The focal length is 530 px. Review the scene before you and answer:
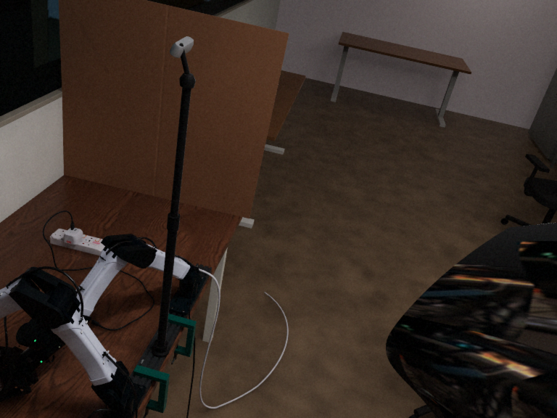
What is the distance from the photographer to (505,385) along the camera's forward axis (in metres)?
1.371

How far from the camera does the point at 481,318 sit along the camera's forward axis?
1.375 m

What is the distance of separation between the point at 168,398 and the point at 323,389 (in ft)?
2.440

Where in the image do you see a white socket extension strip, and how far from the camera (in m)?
(92, 244), 1.948 m

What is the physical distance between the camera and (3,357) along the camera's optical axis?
130.1 centimetres

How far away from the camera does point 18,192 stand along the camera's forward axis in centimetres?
207.9

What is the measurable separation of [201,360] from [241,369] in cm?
20.0

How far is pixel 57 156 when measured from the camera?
230.6 centimetres

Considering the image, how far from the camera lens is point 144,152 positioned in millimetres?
2285

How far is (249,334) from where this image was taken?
279.3cm

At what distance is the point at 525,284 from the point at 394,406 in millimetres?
1469

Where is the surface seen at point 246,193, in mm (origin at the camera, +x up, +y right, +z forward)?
(68, -138, 2307)

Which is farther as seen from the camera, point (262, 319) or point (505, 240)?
point (262, 319)

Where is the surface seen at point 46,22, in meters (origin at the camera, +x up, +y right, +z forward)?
(0.720, -0.896, 2.027)

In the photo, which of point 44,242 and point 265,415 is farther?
point 265,415

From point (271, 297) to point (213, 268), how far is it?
1.103 metres

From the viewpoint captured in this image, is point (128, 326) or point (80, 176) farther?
point (80, 176)

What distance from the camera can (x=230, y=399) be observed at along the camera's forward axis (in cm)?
241.1
